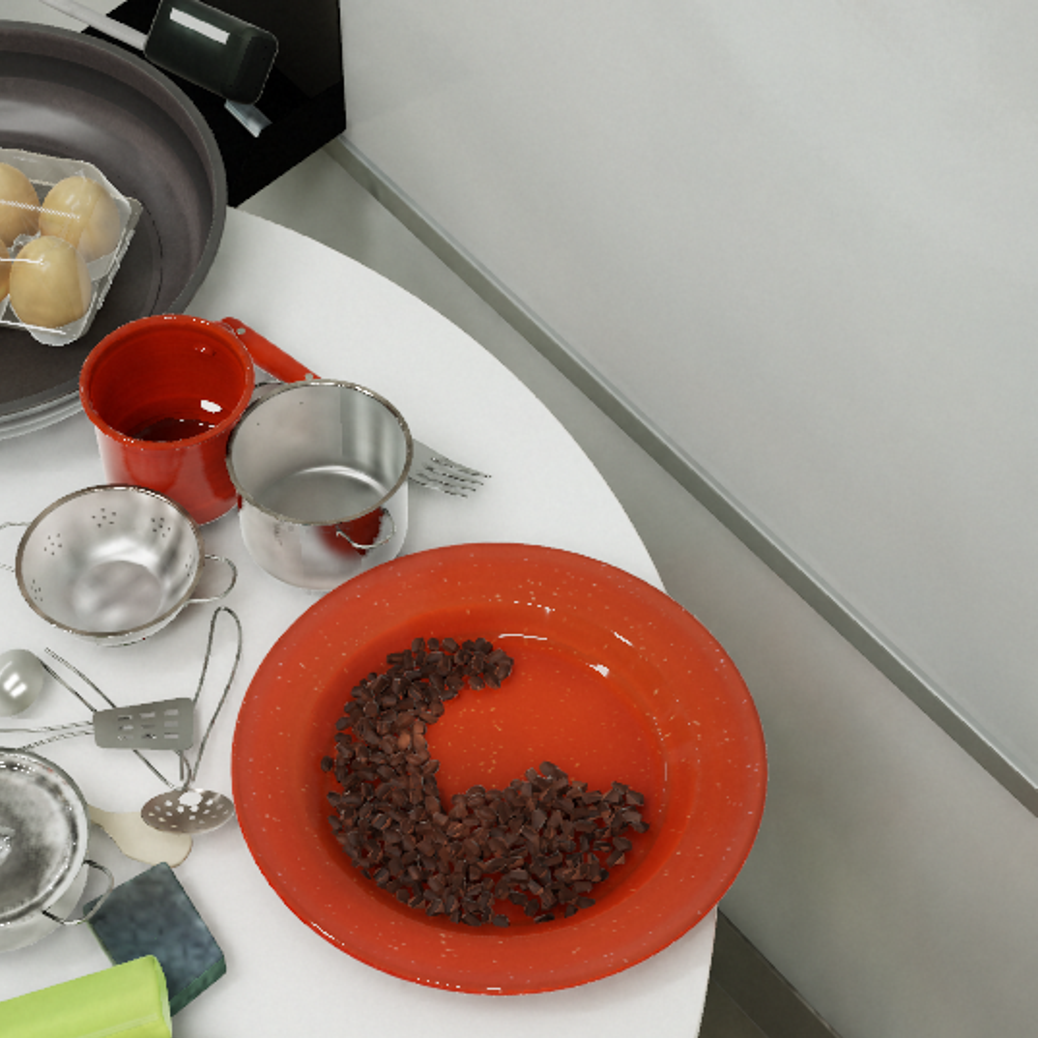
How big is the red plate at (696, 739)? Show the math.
True span ~ 26.1 cm
Edge pixels: (230, 768), (766, 768)
Apparent span = 766 - 230 = 536 px
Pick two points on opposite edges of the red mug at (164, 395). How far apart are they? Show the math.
True span ~ 9.5 cm
Edge pixels: (151, 488), (177, 315)
Apparent span = sqrt((177 - 151)**2 + (488 - 315)**2) = 175 px
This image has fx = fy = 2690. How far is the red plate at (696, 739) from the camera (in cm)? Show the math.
Depth = focal length * true span / apparent span = 2690 * 26.1 / 536 = 131.0 cm
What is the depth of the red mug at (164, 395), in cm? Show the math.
Depth = focal length * true span / apparent span = 2690 * 9.5 / 175 = 146.0 cm
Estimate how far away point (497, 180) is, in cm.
166.5
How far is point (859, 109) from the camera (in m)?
1.309
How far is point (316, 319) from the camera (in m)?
1.523
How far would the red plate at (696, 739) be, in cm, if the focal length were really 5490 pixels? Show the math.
Depth = focal length * true span / apparent span = 5490 * 26.1 / 536 = 267.3 cm
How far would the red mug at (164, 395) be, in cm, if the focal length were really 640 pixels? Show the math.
Depth = focal length * true span / apparent span = 640 * 9.5 / 175 = 34.7 cm
